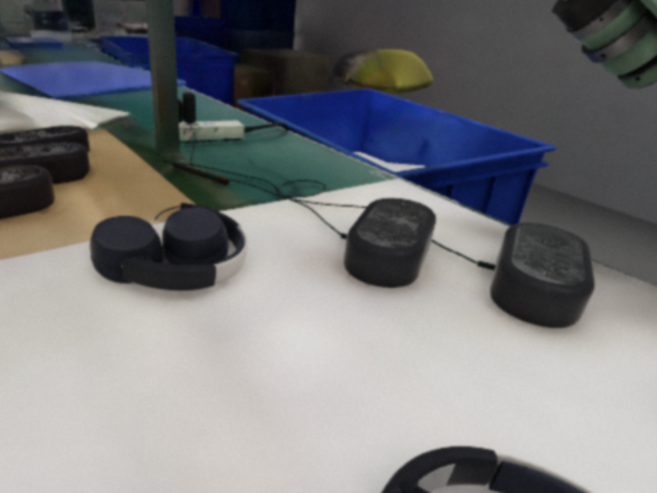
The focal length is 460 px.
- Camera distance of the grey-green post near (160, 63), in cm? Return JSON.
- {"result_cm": 80.6}
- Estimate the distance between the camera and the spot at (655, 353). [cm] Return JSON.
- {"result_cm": 46.3}
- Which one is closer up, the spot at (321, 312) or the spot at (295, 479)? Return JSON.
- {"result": "spot at (295, 479)"}
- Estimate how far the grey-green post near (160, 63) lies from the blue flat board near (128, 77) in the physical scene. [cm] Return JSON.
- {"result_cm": 89.0}
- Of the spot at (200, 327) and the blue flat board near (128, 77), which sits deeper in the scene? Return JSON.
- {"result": "blue flat board near (128, 77)"}
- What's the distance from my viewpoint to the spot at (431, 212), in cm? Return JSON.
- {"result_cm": 59.5}
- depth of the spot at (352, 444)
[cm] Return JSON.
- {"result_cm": 32.2}
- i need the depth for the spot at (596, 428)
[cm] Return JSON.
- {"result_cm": 36.8}
